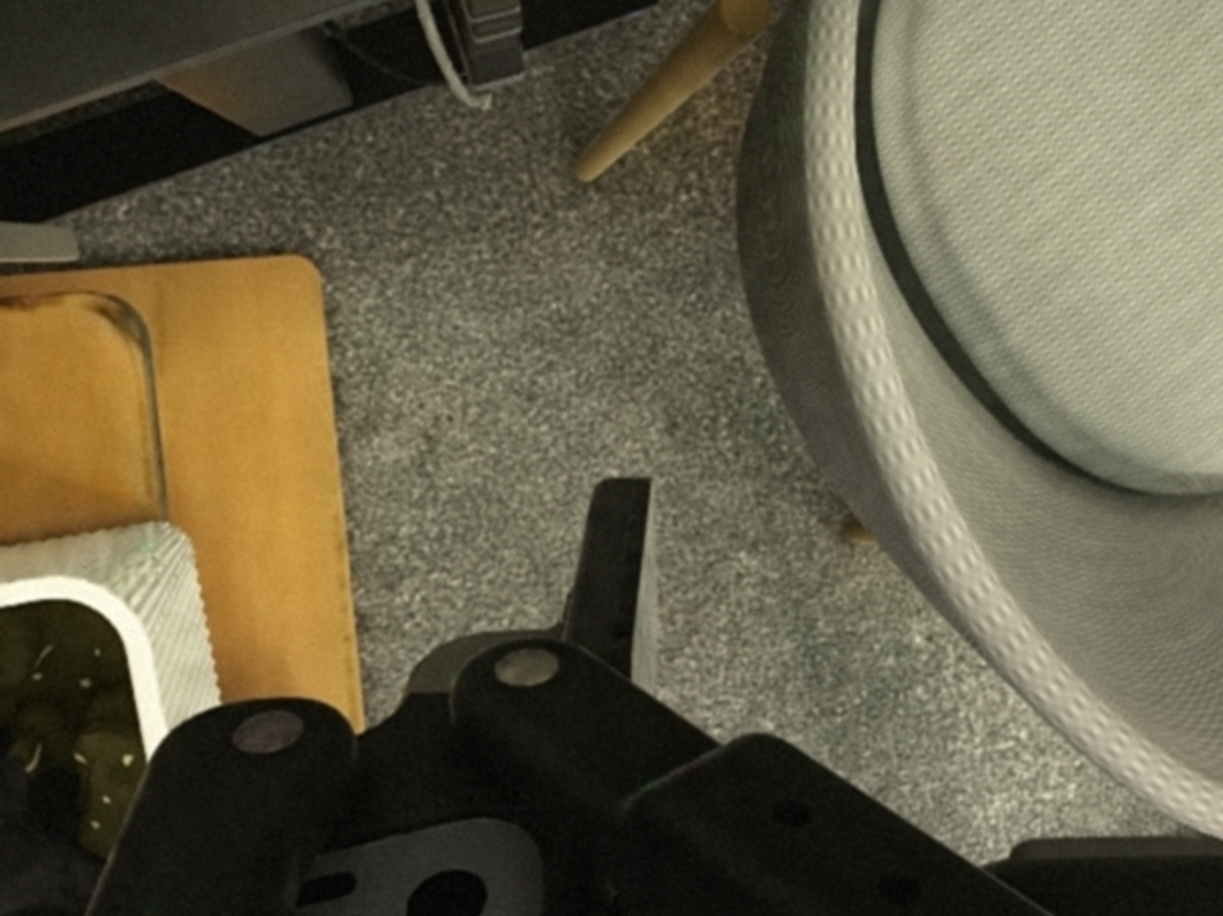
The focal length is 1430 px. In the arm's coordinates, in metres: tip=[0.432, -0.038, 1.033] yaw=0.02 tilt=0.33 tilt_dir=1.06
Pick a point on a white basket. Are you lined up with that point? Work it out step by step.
White basket: pixel (169, 634)
Spot straight below the gripper: (551, 285)
Offset right in the picture ≈ -0.167 m
Offset up in the picture ≈ -0.098 m
Picture right, in the arm's axes = (cos(yaw), sin(yaw)) = (cos(0.02), sin(0.02)) = (1.000, 0.020)
Picture up, in the arm's axes = (-sin(yaw), cos(yaw)) = (-0.020, 1.000)
Move = offset right × picture right + offset up × picture up = -0.167 × (1.000, 0.020) + (-0.098) × (-0.020, 1.000) = (-0.165, -0.101) m
Target = tip + move = (0.432, -0.038) + (-0.165, -0.101) = (0.267, -0.139) m
Length of the move = √((-0.165)² + (-0.101)²) = 0.193 m
Lined up (within 0.02 m)? 0.193 ≥ 0.02, so no
